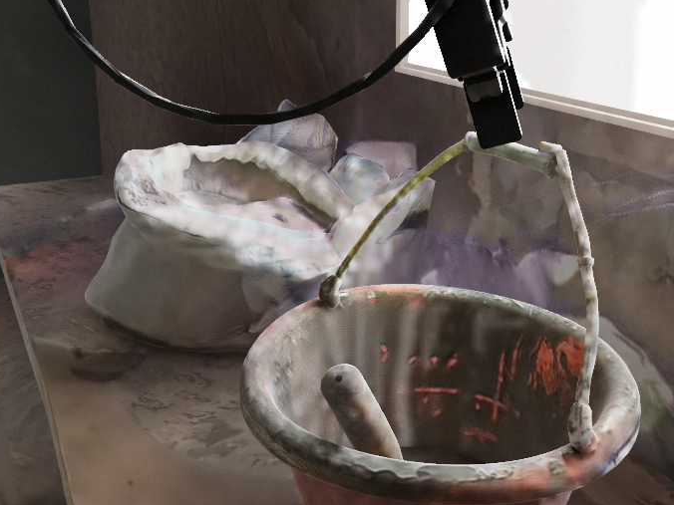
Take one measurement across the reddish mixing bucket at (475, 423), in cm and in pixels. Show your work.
Physical span ≈ 24.5 cm
Edge pixels: (252, 434), (598, 329)
Apparent span = √((598 − 252)² + (434 − 329)²) = 362 px
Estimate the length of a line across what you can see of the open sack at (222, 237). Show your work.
Physical span ≈ 29.1 cm
Edge pixels: (195, 351), (246, 141)
Apparent span = √((246 − 195)² + (351 − 141)²) = 216 px
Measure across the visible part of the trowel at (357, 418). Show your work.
Physical span ≈ 2.9 cm
Edge pixels: (342, 427), (379, 406)
Apparent span = √((379 − 342)² + (427 − 406)²) = 43 px
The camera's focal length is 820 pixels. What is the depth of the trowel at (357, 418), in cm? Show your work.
Distance = focal length × physical span ÷ apparent span = 820 × 2.9 ÷ 43 = 55.3 cm
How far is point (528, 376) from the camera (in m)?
0.725
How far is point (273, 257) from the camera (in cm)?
91.2
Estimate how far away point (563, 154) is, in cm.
57.4
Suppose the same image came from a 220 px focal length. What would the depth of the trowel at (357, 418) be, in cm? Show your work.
Distance = focal length × physical span ÷ apparent span = 220 × 2.9 ÷ 43 = 14.8 cm
